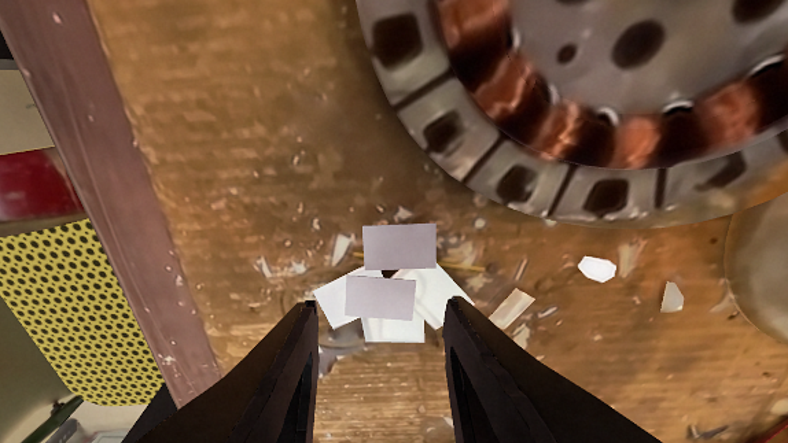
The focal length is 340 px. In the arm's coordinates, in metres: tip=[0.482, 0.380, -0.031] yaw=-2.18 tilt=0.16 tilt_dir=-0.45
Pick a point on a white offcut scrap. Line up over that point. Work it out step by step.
White offcut scrap: pixel (671, 294)
Where the gripper would land: (380, 264)
Offset right in the picture ≈ 0.108 m
Offset up in the picture ≈ -0.013 m
Picture right, in the arm's axes = (cos(yaw), sin(yaw)) = (cos(-2.18), sin(-2.18)) = (-0.572, -0.820)
Picture up, in the arm's axes = (-sin(yaw), cos(yaw)) = (0.820, -0.572)
Move = offset right · picture right + offset up · picture up = 0.108 · (-0.572, -0.820) + (-0.013) · (0.820, -0.572) = (-0.072, -0.081) m
Target = tip + move = (0.482, 0.380) + (-0.072, -0.081) = (0.410, 0.299) m
Distance to move = √((-0.072)² + (-0.081)²) = 0.108 m
Lined up before moving (within 0.02 m)? 0.108 ≥ 0.02, so no
